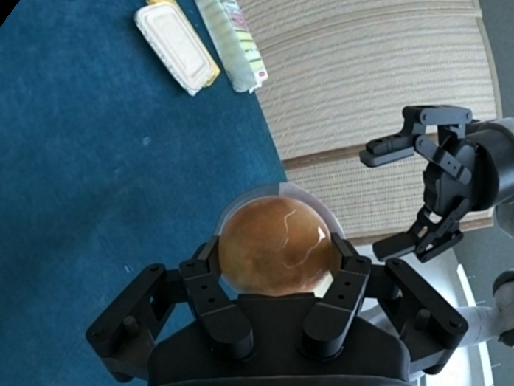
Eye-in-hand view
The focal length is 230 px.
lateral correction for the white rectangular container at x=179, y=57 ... left by 16.1 centimetres
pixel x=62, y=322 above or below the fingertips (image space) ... below
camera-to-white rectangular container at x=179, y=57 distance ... 30.5 centimetres
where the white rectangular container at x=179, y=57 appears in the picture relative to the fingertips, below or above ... above
